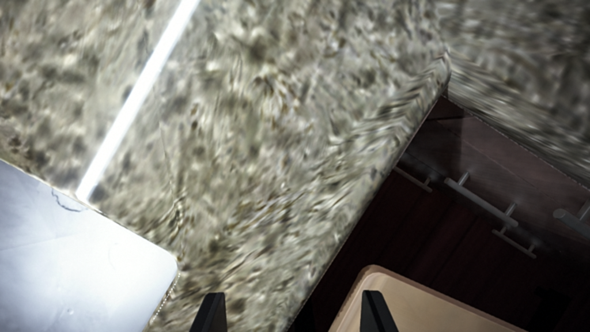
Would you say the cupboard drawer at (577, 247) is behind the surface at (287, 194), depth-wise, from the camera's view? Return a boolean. true
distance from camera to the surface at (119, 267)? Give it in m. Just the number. 0.357
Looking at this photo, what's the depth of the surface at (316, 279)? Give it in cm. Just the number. 20.6
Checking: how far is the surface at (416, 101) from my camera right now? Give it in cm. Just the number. 19.1
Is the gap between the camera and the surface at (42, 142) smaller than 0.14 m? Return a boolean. false
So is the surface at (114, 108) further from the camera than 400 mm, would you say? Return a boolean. false
